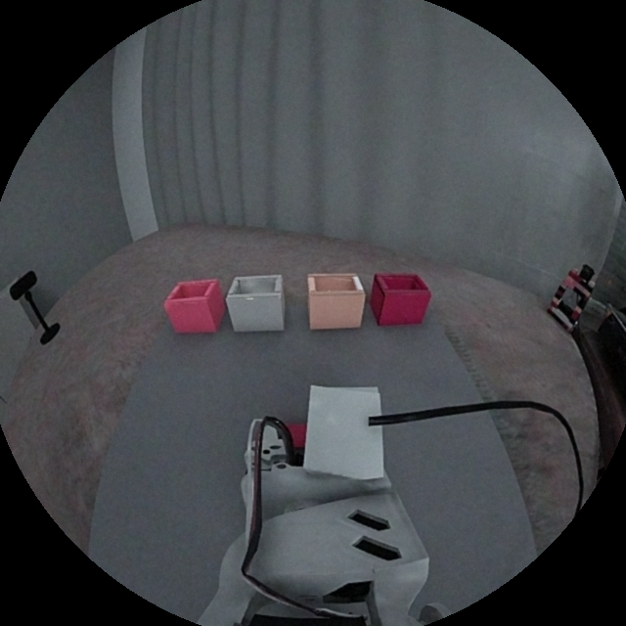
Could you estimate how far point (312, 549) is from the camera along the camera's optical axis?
0.141 feet

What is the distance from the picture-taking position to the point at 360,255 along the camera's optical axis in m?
0.457

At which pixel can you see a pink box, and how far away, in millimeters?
(193, 300), 239 millimeters

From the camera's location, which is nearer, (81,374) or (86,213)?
(81,374)

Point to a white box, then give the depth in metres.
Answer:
[254, 302], 0.245 metres

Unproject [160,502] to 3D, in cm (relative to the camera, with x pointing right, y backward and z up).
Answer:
(-12.1, -10.8, -15.0)

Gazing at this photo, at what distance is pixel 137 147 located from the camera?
2.545ft

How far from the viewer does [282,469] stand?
0.258ft

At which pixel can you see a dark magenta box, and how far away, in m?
[384,302], 0.255 m

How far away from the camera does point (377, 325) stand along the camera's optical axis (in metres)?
0.279

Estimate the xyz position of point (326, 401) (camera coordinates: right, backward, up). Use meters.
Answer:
(0.005, -0.084, -0.034)

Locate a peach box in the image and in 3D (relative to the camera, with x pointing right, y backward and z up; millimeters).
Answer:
(332, 301), at (21, -250, 12)

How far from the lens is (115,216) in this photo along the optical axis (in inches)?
43.73

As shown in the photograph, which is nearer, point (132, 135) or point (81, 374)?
point (81, 374)

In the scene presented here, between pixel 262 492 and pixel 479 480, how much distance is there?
18.1cm

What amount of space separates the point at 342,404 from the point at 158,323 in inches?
12.36

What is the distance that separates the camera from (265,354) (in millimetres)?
241

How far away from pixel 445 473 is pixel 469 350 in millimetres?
169

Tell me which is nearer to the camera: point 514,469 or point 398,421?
point 398,421

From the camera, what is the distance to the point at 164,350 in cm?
23.9

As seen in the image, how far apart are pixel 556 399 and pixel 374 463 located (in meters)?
0.316
